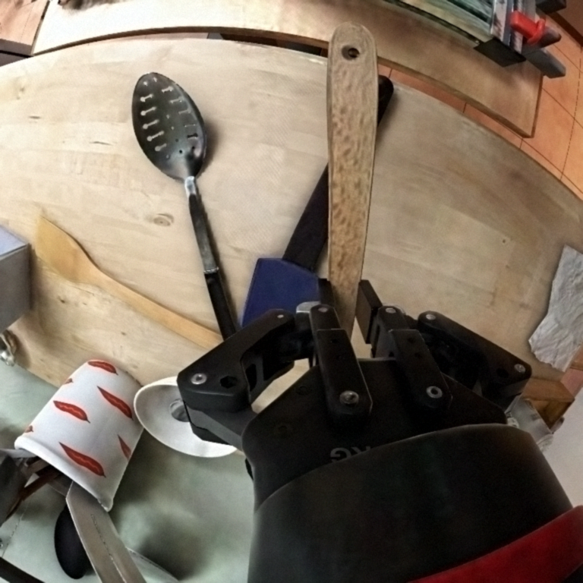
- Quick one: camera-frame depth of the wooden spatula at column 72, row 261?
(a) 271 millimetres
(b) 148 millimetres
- a
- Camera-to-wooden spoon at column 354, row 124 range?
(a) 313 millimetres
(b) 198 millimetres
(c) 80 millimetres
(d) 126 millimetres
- d
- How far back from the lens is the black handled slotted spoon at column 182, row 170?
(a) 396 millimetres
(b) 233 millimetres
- b
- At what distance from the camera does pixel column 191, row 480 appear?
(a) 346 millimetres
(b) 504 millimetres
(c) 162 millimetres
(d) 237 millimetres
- a
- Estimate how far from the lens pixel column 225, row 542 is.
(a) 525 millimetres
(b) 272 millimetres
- b
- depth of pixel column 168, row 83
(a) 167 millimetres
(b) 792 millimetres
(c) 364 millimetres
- a
